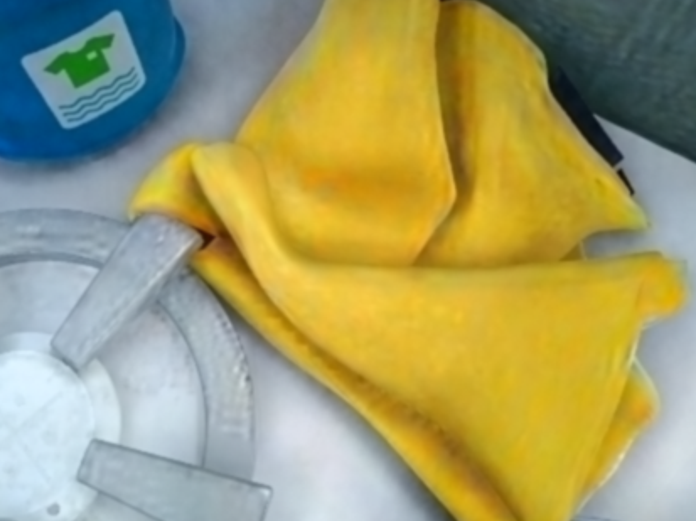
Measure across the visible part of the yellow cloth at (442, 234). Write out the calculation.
Real size ≈ 13.9 cm
Edge pixels: (275, 77), (645, 426)
Apparent size = √((645 - 275)² + (426 - 77)²) = 509 px
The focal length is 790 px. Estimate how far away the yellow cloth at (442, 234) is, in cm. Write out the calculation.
Distance = focal length × real size / apparent size = 790 × 13.9 / 509 = 21.6 cm
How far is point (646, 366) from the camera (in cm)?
22.7
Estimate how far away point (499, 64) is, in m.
0.219
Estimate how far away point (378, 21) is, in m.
0.216
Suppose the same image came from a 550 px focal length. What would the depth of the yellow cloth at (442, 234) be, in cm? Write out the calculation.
Distance = focal length × real size / apparent size = 550 × 13.9 / 509 = 15.0 cm
